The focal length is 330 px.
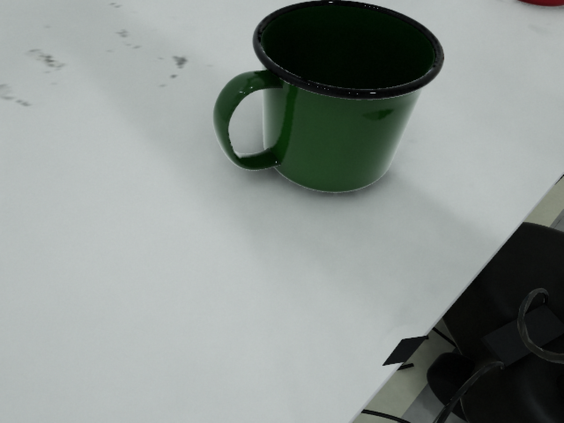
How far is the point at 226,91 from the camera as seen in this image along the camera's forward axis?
154 millimetres

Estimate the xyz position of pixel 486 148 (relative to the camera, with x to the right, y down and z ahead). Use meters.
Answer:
(0.145, -0.045, 0.236)

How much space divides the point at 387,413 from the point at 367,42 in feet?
2.163

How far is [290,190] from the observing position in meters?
0.206

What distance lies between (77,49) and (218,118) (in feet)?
0.756

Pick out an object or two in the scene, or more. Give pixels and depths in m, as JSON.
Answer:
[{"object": "green mug", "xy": [346, 126], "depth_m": 0.160}]

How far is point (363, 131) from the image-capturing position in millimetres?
164

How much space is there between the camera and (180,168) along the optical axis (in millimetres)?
214

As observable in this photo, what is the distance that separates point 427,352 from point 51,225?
28.79 inches

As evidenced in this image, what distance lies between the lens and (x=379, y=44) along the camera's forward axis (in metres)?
0.205

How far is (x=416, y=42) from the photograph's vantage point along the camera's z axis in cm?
18.4

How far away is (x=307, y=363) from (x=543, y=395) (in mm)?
480

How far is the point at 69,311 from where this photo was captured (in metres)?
0.156

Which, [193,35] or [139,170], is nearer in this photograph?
[139,170]

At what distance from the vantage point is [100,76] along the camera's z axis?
0.899 ft

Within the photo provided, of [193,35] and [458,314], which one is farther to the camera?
[458,314]

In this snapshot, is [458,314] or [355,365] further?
[458,314]

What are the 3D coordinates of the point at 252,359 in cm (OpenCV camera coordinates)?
(-1.3, 6.5, 14.6)
